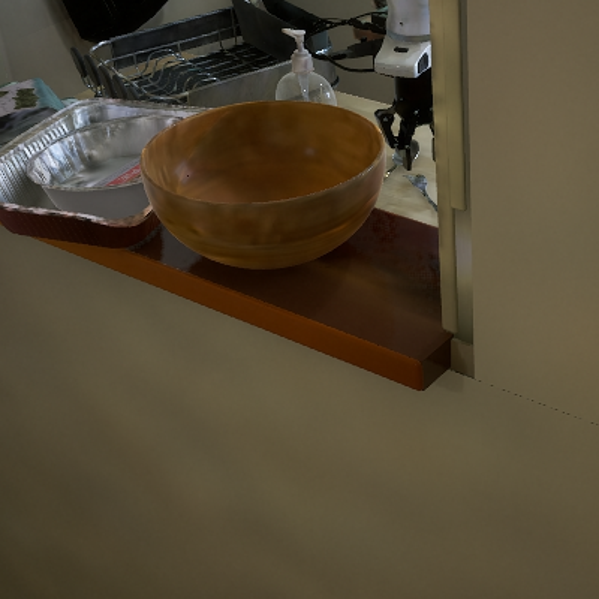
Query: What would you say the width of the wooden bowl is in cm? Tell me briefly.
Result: Maybe 26 cm.
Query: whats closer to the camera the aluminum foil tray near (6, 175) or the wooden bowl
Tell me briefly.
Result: The wooden bowl, I think.
